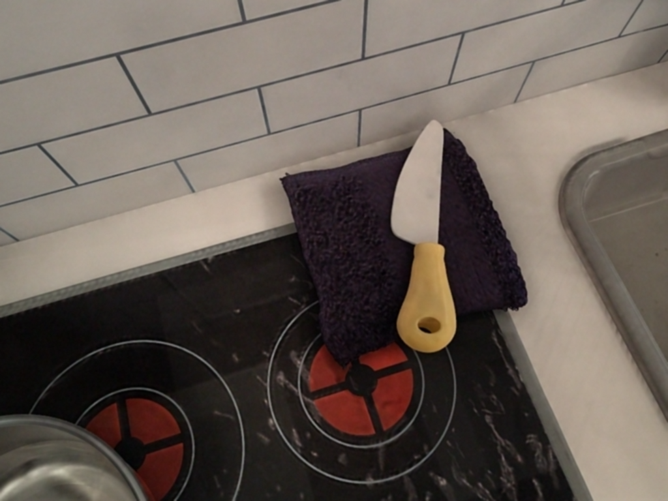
camera to the knife at 423,201 distance pls
A: 52 in
B: 18 in
C: 30 in
D: 11 in
D
Looking at this photo, what's the depth of the dark purple cloth at 361,237?
A: 16 in
B: 10 in
C: 7 in
D: 4 in
B
Any idea how far point 30,309 is from the knife at 423,201?
A: 14 in
B: 8 in
B
What's the distance from my viewpoint to point 215,262?
A: 11 in
B: 5 in
C: 8 in
A
I'd like to know the distance between the dark purple cloth at 361,237 and point 293,187.
A: 2 in
B: 3 in
C: 6 in
A
Depth estimate for point 30,309, please.
A: 23 in
B: 11 in
B
Measure how far point 269,84 and point 215,262 are from each other.
A: 6 in
B: 18 in
C: 11 in
D: 4 in
D
